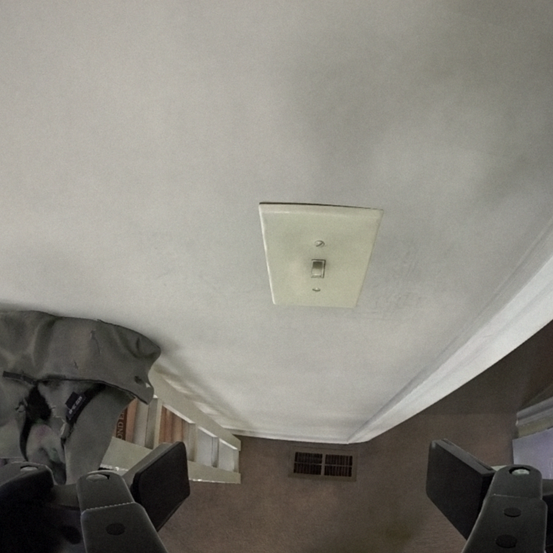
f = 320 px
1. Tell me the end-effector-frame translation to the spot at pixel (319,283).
11 millimeters to the right, 88 millimeters up, 140 millimeters forward
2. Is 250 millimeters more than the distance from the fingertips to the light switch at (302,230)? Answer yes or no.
yes
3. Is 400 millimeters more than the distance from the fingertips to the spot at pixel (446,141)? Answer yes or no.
yes
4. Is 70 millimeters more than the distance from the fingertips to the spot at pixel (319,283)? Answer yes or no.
no
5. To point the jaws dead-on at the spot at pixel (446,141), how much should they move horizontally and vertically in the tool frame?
73 millimeters to the right, 144 millimeters up
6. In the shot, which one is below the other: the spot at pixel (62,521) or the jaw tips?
the spot at pixel (62,521)
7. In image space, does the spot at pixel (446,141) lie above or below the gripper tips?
above
